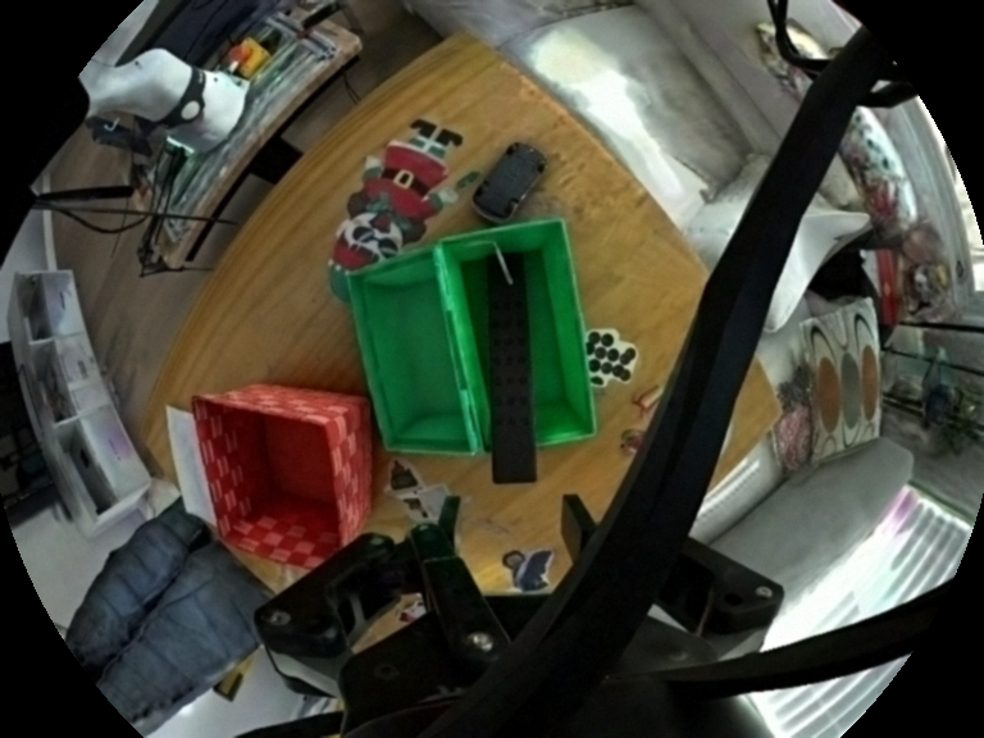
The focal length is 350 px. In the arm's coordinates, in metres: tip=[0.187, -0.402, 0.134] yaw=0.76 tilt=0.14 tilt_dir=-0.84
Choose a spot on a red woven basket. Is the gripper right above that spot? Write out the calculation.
Red woven basket: pixel (292, 501)
Spot straight below the gripper: (507, 466)
Error right in the image ≈ -0.203 m
Error up in the image ≈ -0.082 m
Image right, in the arm's axes = (cos(yaw), sin(yaw)) = (cos(0.76), sin(0.76)) = (0.725, 0.689)
Image up, in the arm's axes = (-sin(yaw), cos(yaw)) = (-0.689, 0.725)
Move = error right × image right + error up × image up = -0.203 × (0.725, 0.689) + (-0.082) × (-0.689, 0.725) = (-0.091, -0.199) m
Goal = tip + move = (0.187, -0.402) + (-0.091, -0.199) = (0.096, -0.601) m
Length of the move = √((-0.091)² + (-0.199)²) = 0.219 m
Lined up (within 0.02 m)? 0.219 ≥ 0.02, so no
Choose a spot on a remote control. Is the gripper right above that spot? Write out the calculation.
Remote control: pixel (505, 358)
Spot straight below the gripper: (507, 466)
Error right in the image ≈ -0.001 m
Error up in the image ≈ 0.063 m
Image right, in the arm's axes = (cos(yaw), sin(yaw)) = (cos(0.76), sin(0.76)) = (0.725, 0.689)
Image up, in the arm's axes = (-sin(yaw), cos(yaw)) = (-0.689, 0.725)
Move = error right × image right + error up × image up = -0.001 × (0.725, 0.689) + 0.063 × (-0.689, 0.725) = (-0.044, 0.045) m
Goal = tip + move = (0.187, -0.402) + (-0.044, 0.045) = (0.143, -0.357) m
Length of the move = √((-0.044)² + 0.045²) = 0.063 m
Lined up (within 0.02 m)? 0.063 ≥ 0.02, so no
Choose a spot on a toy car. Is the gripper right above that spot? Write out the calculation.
Toy car: pixel (510, 174)
Spot straight below the gripper: (507, 466)
Error right in the image ≈ 0.004 m
Error up in the image ≈ 0.194 m
Image right, in the arm's axes = (cos(yaw), sin(yaw)) = (cos(0.76), sin(0.76)) = (0.725, 0.689)
Image up, in the arm's axes = (-sin(yaw), cos(yaw)) = (-0.689, 0.725)
Move = error right × image right + error up × image up = 0.004 × (0.725, 0.689) + 0.194 × (-0.689, 0.725) = (-0.131, 0.143) m
Goal = tip + move = (0.187, -0.402) + (-0.131, 0.143) = (0.056, -0.259) m
Length of the move = √((-0.131)² + 0.143²) = 0.194 m
Lined up (within 0.02 m)? 0.194 ≥ 0.02, so no
